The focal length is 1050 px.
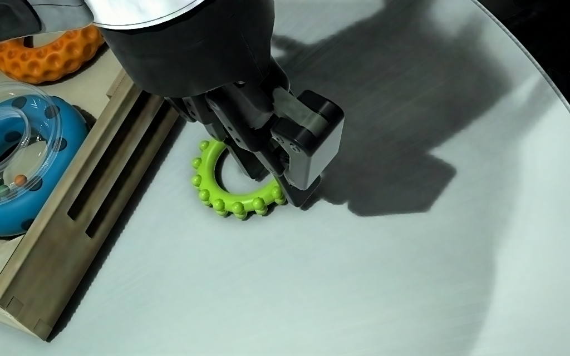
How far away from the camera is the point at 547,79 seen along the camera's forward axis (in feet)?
1.872

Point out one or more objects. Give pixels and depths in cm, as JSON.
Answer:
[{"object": "yellow green ring", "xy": [230, 202], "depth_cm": 58.0}, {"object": "clear ring", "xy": [36, 103], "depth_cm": 60.8}]

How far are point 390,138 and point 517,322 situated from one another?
0.133 m

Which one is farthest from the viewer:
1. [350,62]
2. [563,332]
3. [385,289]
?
[350,62]

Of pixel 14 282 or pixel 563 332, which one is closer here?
pixel 563 332

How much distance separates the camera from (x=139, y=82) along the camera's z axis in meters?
0.467

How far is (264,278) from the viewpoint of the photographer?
0.560 metres

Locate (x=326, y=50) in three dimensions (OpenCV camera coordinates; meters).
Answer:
(0.025, -0.077, 0.631)

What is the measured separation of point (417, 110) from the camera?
23.11 inches

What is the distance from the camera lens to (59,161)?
2.002ft

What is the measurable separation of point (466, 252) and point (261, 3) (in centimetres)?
17.2

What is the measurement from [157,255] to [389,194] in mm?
135

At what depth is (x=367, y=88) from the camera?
606 millimetres

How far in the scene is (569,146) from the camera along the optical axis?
1.786 feet

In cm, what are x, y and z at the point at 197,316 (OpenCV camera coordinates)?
(-4.7, 7.5, 56.1)

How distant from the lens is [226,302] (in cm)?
56.0

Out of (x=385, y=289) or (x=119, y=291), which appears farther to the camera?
(x=119, y=291)

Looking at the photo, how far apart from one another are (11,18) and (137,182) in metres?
0.207
